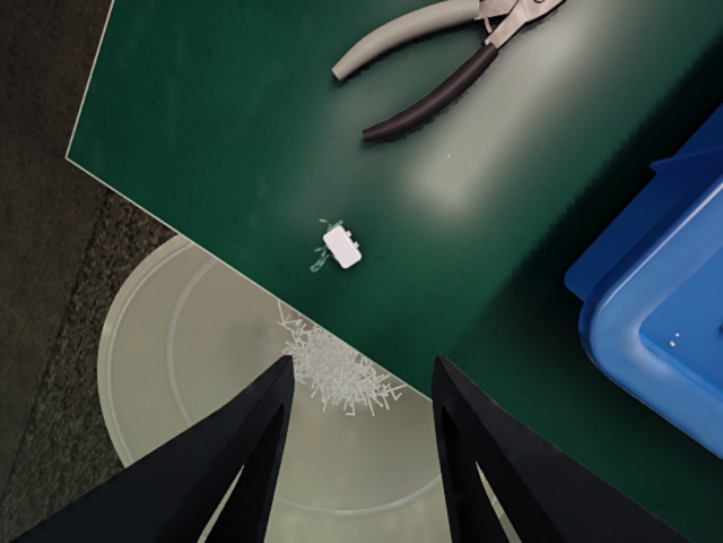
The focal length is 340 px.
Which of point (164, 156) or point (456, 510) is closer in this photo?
point (456, 510)

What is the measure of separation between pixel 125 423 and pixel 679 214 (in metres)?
0.726

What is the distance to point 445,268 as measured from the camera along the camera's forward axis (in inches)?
7.97

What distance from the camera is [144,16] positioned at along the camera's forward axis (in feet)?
0.629

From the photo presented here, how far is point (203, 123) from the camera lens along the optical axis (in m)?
0.202

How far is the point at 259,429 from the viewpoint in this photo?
78mm

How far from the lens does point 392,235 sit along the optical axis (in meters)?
0.202

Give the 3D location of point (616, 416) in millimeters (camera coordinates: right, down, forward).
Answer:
(158, 90, 210)

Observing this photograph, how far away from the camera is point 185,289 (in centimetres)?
58.4

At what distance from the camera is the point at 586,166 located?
0.177 metres

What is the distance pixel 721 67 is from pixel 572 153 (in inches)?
2.73

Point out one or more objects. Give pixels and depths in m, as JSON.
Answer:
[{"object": "cutting pliers", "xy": [454, 84], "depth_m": 0.166}]

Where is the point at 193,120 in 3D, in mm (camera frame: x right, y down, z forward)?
(-101, -90, 203)

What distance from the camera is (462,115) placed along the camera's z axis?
18.0cm

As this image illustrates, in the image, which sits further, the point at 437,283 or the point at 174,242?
the point at 174,242

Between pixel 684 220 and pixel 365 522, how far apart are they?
736mm

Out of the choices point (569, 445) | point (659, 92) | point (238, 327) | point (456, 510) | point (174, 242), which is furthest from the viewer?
point (238, 327)

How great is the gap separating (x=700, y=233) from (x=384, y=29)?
15.4 centimetres
